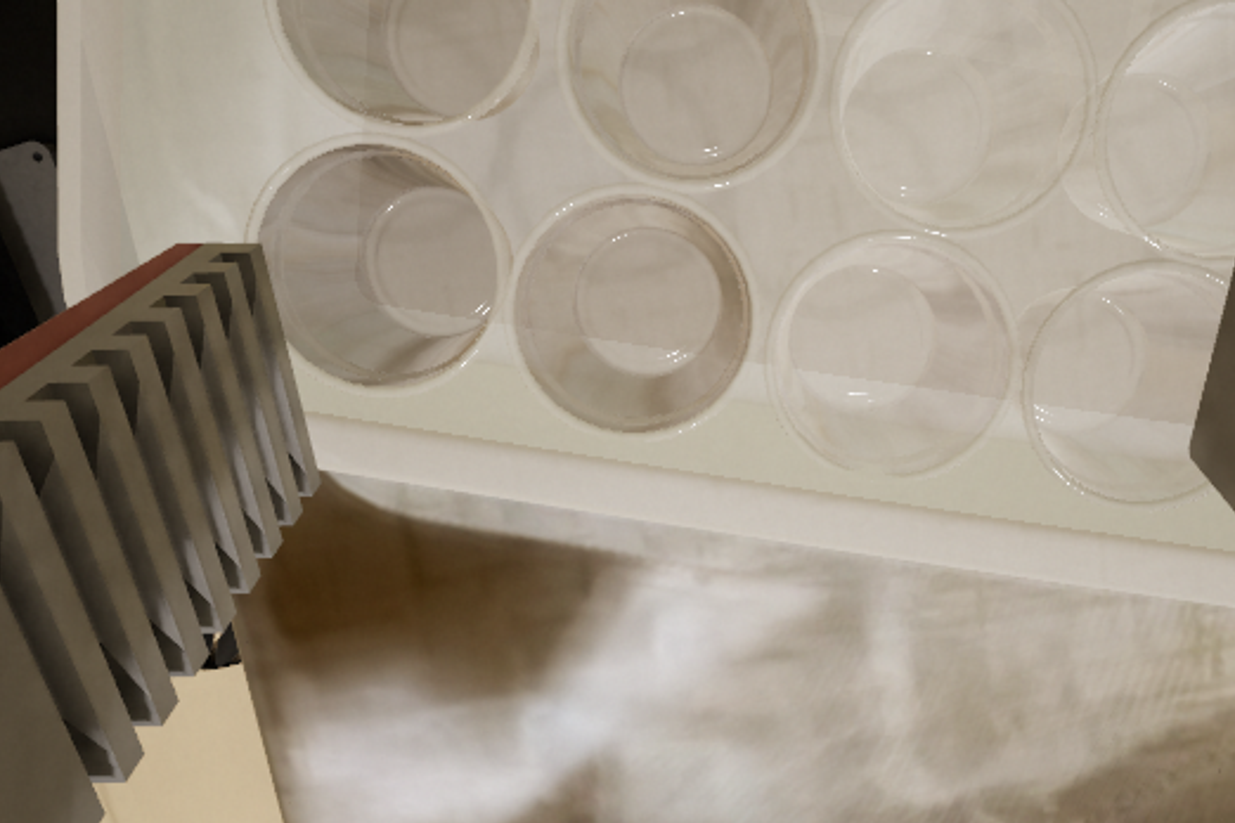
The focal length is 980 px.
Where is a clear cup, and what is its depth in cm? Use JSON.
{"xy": [668, 280], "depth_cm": 20.5}
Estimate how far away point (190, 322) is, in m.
0.061
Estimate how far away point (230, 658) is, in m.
0.908
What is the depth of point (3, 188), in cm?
66.4
